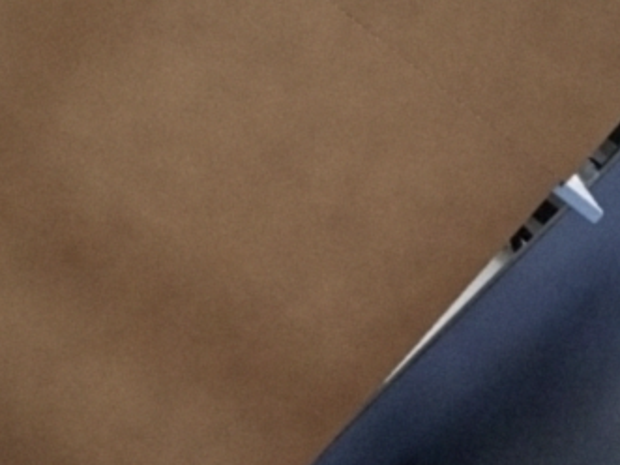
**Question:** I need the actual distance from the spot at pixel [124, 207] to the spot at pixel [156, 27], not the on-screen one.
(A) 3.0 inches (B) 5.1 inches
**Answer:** (B) 5.1 inches

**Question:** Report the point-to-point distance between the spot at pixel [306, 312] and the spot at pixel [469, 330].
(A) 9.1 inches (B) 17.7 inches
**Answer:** (B) 17.7 inches

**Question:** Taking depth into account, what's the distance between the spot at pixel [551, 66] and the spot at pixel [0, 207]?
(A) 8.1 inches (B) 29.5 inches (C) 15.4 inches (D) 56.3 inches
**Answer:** (C) 15.4 inches

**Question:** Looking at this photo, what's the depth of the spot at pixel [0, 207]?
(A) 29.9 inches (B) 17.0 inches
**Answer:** (A) 29.9 inches

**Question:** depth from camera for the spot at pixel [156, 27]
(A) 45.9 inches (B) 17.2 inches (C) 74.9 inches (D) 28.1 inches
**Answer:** (D) 28.1 inches

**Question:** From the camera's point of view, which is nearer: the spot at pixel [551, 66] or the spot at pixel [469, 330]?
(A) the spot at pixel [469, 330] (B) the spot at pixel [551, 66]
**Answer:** (B) the spot at pixel [551, 66]

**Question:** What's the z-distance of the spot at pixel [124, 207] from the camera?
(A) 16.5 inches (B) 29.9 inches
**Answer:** (B) 29.9 inches

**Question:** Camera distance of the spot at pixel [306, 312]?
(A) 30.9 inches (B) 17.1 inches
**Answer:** (A) 30.9 inches

